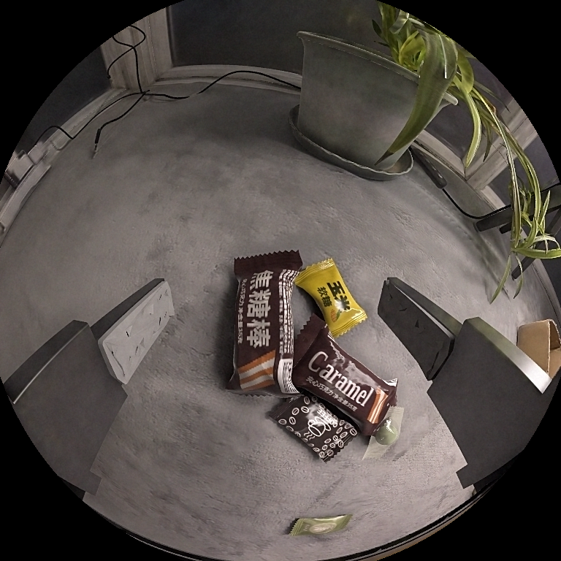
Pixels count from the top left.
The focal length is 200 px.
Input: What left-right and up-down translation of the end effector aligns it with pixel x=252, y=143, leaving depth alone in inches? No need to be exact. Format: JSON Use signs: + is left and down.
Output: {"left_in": 1, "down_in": -4}
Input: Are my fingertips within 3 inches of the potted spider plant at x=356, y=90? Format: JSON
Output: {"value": false}
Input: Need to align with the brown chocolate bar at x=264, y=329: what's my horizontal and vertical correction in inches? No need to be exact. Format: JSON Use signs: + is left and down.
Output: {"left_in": 0, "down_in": 1}
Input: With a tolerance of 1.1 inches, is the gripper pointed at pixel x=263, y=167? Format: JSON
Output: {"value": false}
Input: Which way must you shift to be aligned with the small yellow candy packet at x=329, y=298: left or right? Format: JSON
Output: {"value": "right"}
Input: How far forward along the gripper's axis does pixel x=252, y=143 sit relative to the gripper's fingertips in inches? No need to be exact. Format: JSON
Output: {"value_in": 6}
